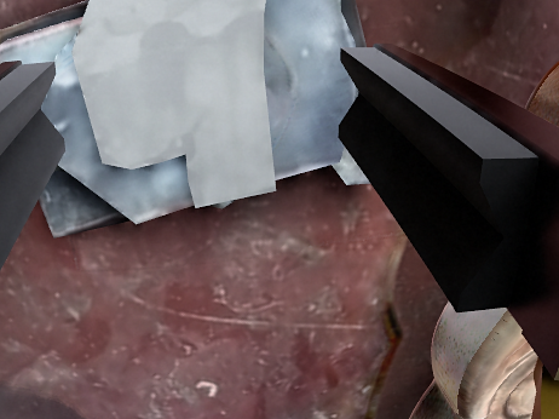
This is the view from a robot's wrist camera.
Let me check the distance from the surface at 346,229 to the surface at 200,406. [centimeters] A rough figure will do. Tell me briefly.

About 10 cm apart.

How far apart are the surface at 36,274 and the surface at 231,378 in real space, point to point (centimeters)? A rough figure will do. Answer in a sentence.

They're about 9 cm apart.

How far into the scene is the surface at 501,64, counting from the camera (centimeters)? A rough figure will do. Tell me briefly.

About 20 cm from the camera.

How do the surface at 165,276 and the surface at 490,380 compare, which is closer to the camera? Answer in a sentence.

It's the surface at 490,380.

